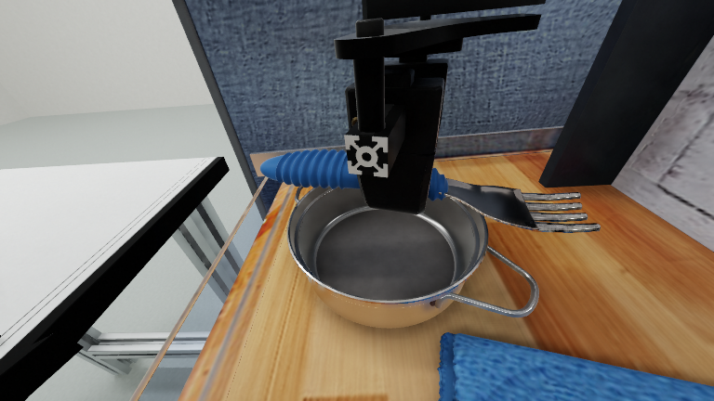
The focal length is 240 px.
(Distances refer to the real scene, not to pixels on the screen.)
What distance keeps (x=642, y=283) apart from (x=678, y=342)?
29 mm

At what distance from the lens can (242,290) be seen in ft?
0.426

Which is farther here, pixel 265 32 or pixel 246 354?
pixel 265 32

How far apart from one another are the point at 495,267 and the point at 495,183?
0.089 meters

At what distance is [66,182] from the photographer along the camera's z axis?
26.2cm

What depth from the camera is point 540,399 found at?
0.268ft

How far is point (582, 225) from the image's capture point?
8.8cm

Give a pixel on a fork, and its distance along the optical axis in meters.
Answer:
(508, 199), 0.104 meters

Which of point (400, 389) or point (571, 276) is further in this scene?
point (571, 276)

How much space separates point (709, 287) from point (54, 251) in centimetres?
39.7

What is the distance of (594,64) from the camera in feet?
0.458

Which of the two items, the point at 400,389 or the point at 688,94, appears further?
the point at 688,94

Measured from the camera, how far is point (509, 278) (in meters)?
0.124

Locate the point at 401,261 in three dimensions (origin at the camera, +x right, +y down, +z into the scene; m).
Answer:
(0.025, 0.035, 0.136)

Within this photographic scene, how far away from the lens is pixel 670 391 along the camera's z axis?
79mm

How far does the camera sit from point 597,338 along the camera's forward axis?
100 millimetres

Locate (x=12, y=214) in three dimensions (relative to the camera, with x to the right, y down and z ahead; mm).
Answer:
(-316, 13, 217)

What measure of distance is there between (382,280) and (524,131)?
19.4 cm
